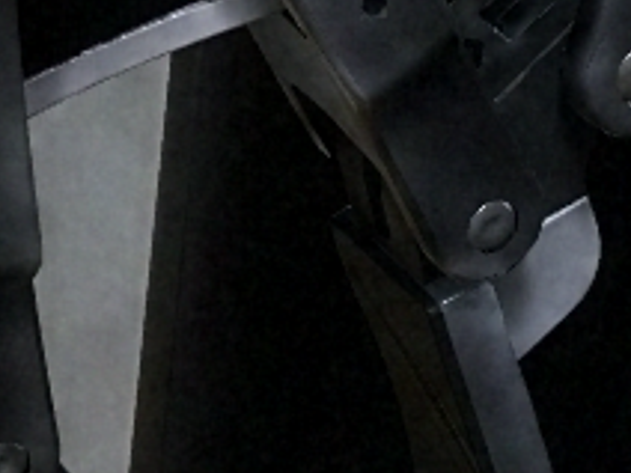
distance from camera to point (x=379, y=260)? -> 16.0 inches
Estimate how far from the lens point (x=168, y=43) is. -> 14.7 inches
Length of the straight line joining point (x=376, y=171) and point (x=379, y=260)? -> 0.3 inches
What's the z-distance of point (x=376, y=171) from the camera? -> 15.9 inches
